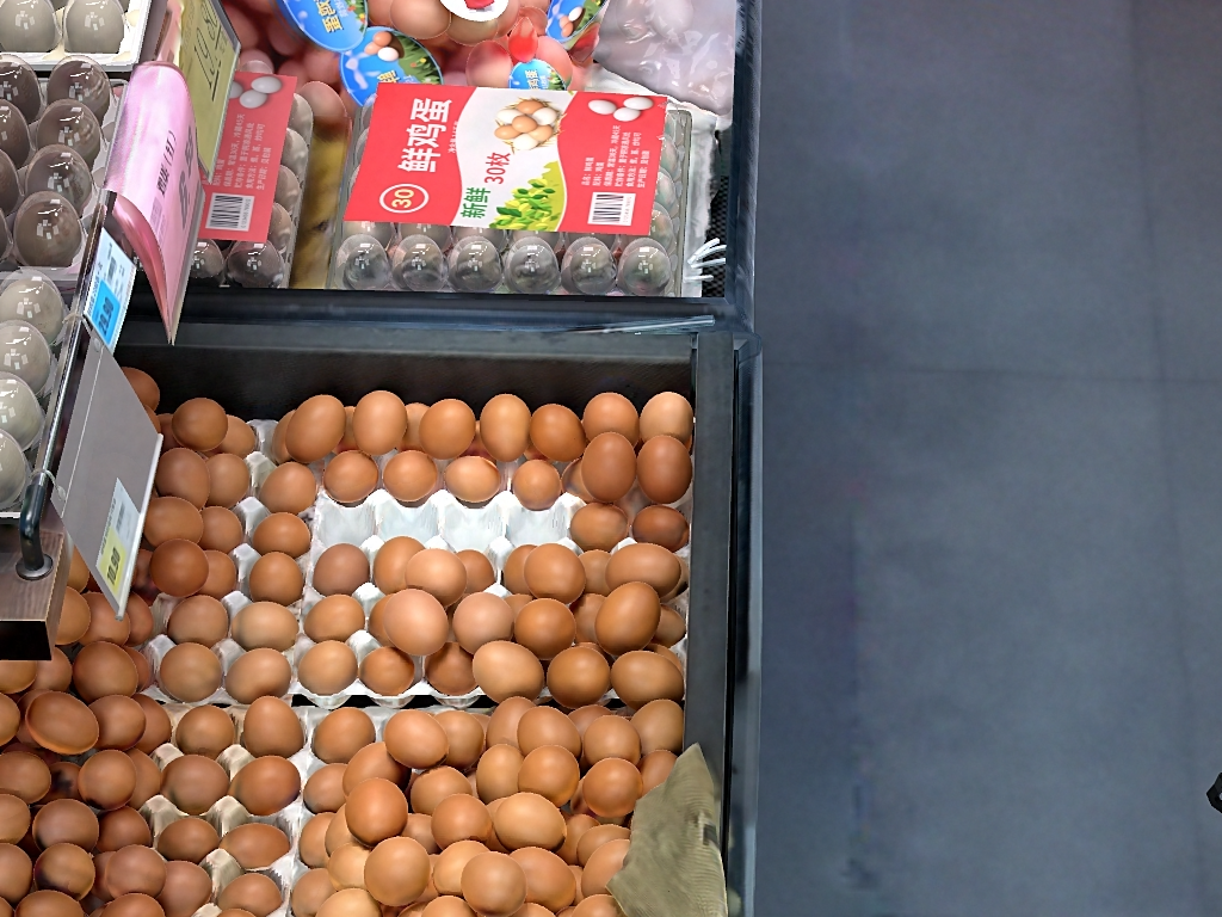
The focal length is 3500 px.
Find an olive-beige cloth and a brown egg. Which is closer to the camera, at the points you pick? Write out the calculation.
Olive-beige cloth: at (678, 841), depth ≈ 232.8 cm
Brown egg: at (658, 463), depth ≈ 263.9 cm
Comparison: 232.8 < 263.9
Closer to the camera: olive-beige cloth
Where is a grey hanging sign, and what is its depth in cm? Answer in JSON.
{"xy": [122, 473], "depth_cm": 212.7}
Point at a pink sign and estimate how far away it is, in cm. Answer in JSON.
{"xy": [164, 129], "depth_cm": 225.4}
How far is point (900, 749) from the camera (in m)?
3.550
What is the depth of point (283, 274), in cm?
278.6
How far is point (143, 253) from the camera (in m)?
2.227
